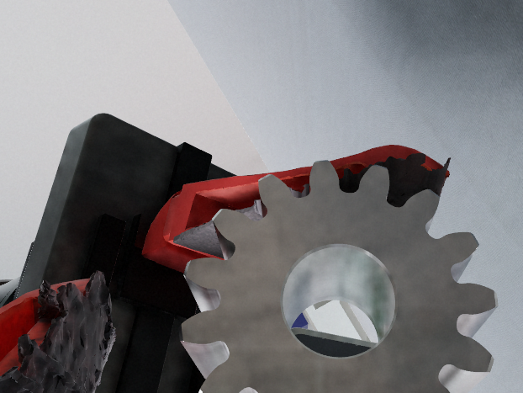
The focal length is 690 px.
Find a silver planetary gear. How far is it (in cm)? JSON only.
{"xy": [428, 321], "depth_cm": 9.0}
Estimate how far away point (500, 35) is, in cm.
26.4
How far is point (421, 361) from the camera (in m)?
0.087
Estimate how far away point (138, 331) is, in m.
0.150
